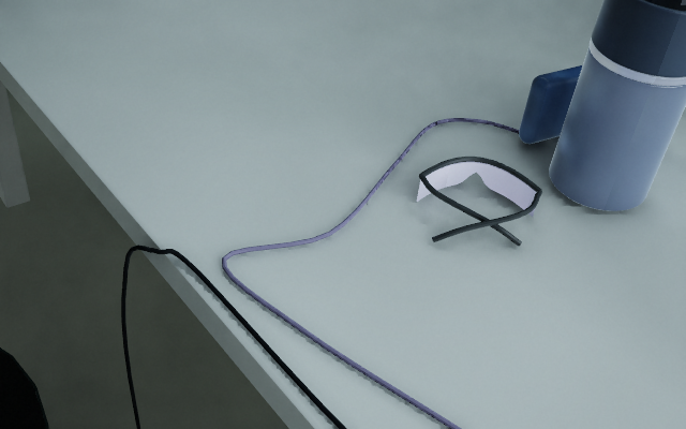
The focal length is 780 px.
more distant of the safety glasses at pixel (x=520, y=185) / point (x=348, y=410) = The safety glasses at pixel (x=520, y=185).
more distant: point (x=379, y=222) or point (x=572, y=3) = Point (x=572, y=3).
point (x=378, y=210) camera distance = 55.0 centimetres.
